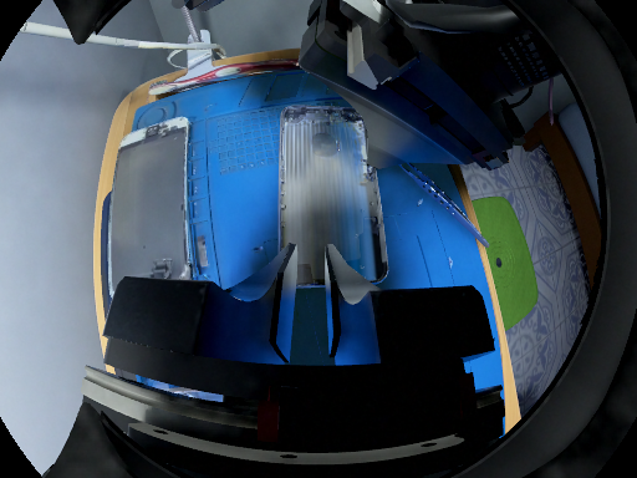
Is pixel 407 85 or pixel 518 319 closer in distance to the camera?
pixel 407 85

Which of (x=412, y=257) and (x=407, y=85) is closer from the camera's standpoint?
(x=407, y=85)

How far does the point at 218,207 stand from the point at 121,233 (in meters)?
0.083

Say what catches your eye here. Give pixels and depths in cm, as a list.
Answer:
- silver tweezers [463,222]: 19.2 cm
- phone screen assembly [159,225]: 15.7 cm

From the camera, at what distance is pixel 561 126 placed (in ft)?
2.019

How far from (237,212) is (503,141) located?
6.74 inches

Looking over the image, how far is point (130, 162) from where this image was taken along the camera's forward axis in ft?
0.548

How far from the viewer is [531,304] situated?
0.437 m

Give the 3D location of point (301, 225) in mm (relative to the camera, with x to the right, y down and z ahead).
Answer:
(-12, -9, 181)

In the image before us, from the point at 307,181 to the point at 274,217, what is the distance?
3.8 centimetres

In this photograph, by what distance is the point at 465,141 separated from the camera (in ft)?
0.288

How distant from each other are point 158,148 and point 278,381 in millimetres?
215

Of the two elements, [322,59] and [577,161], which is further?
[577,161]

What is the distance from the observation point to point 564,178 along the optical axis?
2.169 feet

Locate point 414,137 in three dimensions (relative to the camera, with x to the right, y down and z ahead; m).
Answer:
(0.045, -0.047, 0.104)

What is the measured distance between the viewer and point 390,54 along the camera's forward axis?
0.048 metres

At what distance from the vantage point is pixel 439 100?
6.3 centimetres

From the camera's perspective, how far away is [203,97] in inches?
8.02
